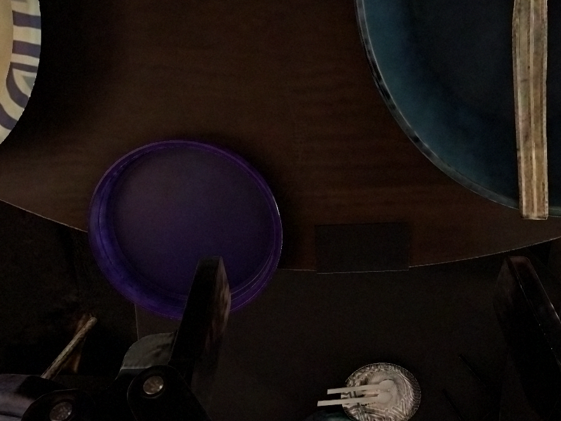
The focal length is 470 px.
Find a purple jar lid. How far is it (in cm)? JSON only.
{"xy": [200, 187], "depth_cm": 23.6}
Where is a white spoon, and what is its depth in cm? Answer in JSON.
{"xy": [383, 384], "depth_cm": 105.3}
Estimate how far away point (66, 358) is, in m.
1.359
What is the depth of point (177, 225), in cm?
24.2
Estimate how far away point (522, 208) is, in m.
0.171
